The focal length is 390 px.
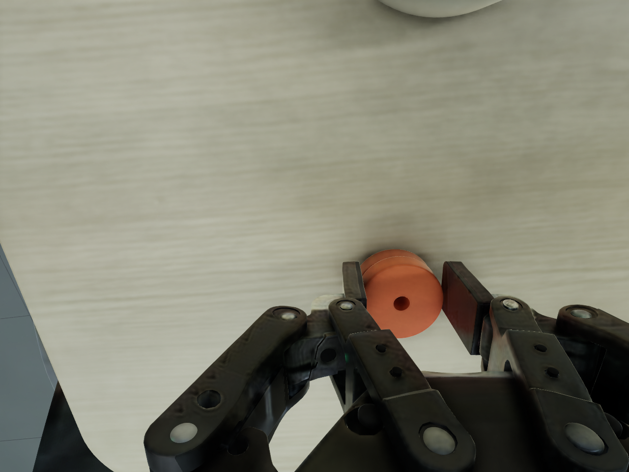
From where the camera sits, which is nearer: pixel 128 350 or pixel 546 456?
pixel 546 456

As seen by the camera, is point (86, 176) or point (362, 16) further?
point (86, 176)

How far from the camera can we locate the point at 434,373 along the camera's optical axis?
95 mm

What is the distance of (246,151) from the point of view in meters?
0.162

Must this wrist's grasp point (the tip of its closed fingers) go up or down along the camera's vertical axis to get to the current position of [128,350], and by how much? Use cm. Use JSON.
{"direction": "down", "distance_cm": 4.0}

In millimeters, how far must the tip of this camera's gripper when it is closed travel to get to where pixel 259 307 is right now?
70

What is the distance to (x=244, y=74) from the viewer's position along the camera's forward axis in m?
0.150

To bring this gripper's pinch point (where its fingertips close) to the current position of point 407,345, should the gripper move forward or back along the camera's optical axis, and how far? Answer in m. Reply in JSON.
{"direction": "forward", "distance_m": 0.030}

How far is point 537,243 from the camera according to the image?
0.176 meters

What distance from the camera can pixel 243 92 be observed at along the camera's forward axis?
153 millimetres

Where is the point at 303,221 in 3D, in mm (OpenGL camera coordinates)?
(-5, 7, -174)

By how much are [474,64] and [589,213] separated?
84mm

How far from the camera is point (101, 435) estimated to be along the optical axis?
229 millimetres

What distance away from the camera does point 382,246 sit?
178mm

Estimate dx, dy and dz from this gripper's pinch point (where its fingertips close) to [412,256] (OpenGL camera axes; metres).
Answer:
(0.007, 0.011, -0.003)

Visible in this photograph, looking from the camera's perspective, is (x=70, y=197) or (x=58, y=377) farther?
(x=58, y=377)

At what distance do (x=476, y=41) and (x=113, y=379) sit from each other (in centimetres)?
23.7

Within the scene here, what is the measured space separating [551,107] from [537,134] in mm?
11

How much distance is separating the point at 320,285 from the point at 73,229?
0.117 m

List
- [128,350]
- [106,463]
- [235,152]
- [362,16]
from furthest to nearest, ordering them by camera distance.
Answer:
1. [106,463]
2. [128,350]
3. [235,152]
4. [362,16]

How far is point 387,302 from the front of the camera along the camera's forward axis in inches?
6.46

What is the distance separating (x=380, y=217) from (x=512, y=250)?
6.3 cm

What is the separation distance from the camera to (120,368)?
209mm

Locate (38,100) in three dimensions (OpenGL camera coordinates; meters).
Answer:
(-0.111, 0.055, -0.155)

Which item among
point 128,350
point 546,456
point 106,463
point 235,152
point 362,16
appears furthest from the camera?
point 106,463

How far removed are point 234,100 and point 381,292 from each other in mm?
98

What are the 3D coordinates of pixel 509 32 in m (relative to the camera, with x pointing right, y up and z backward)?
(0.072, 0.075, -0.143)
